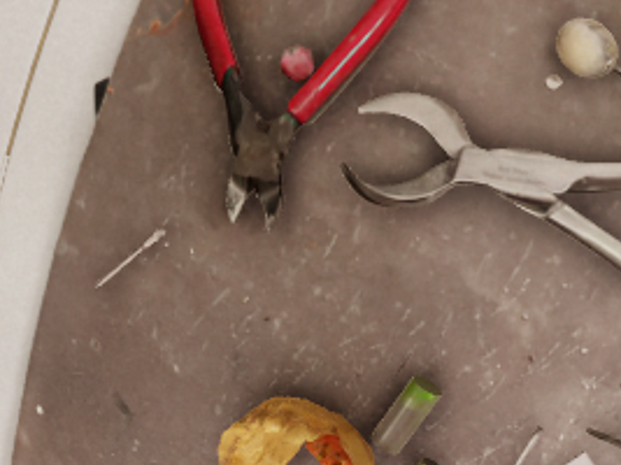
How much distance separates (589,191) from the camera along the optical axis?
196mm

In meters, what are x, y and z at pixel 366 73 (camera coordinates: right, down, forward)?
(0.018, -0.055, 0.226)

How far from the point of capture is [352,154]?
22.9 cm

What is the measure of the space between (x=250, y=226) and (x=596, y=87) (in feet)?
0.42

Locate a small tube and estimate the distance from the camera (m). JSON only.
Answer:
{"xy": [394, 431], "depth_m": 0.214}

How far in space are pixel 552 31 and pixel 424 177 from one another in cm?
6.5

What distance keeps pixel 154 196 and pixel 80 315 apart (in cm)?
6.1

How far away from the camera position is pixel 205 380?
251mm

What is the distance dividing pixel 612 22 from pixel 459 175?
0.07 m

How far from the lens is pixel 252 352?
0.800 feet

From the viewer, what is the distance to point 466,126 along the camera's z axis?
0.708ft

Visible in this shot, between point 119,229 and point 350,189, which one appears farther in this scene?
point 119,229

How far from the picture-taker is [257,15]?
9.38 inches

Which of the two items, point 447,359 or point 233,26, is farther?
point 233,26

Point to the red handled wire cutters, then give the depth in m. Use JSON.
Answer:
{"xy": [257, 133], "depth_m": 0.231}

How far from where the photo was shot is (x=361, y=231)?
9.00 inches

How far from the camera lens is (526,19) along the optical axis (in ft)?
0.68

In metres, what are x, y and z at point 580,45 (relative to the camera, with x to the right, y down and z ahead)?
(0.079, -0.058, 0.187)

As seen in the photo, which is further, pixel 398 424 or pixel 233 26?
pixel 233 26
